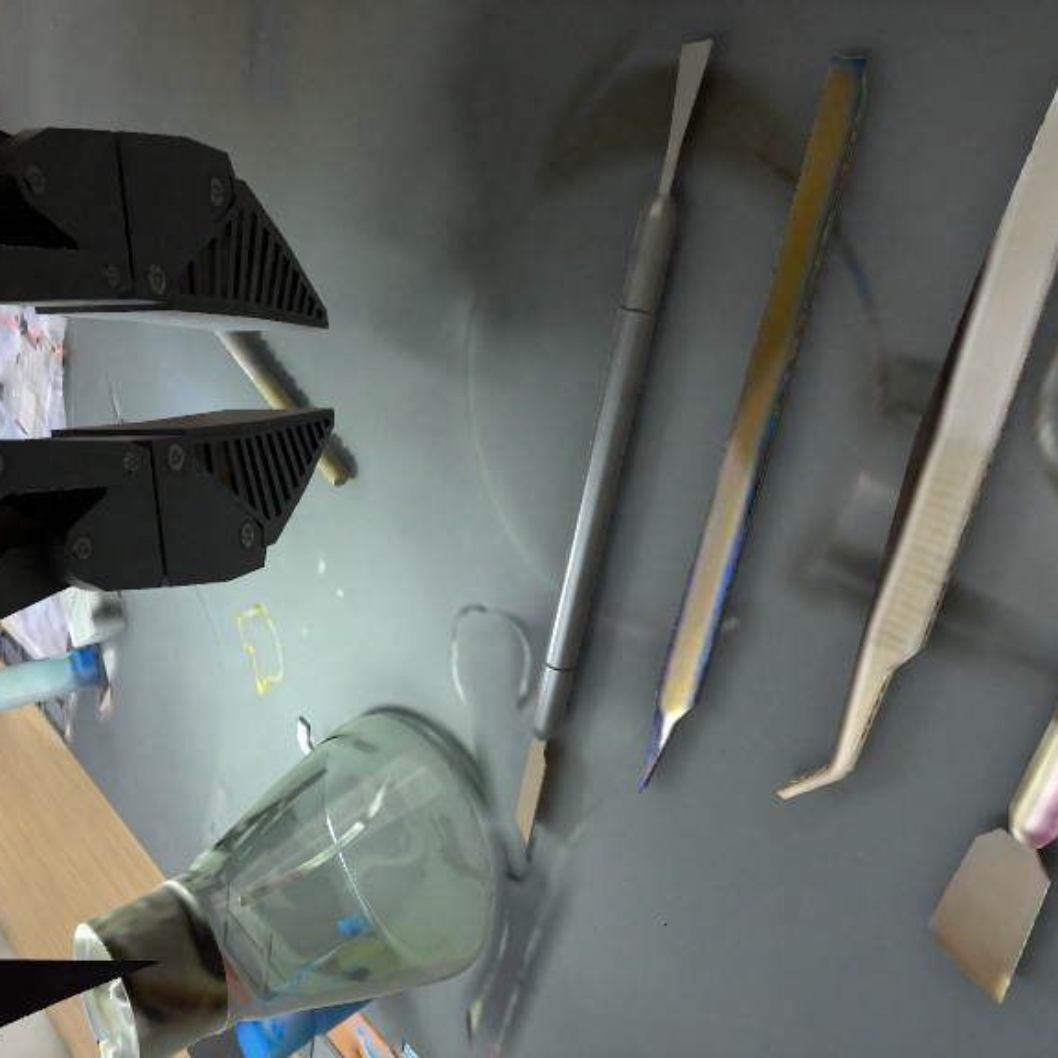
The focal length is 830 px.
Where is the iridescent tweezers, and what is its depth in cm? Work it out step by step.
Location: (733, 483)
Edge pixels: (662, 756), (856, 59)
Size in pixels = √((856 − 662)² + (756 − 59)²) = 723 px
Real size ≈ 13.6 cm
Depth = focal length × real size / size in pixels = 830 × 13.6 / 723 = 15.6 cm
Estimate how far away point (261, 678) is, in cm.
30.3
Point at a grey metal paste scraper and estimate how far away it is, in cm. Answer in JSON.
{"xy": [645, 274], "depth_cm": 16.1}
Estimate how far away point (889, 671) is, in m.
0.14
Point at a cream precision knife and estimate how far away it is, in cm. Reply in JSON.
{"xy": [256, 366], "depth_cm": 26.1}
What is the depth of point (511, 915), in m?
0.23
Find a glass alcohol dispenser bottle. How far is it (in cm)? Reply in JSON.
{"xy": [272, 904], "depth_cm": 20.1}
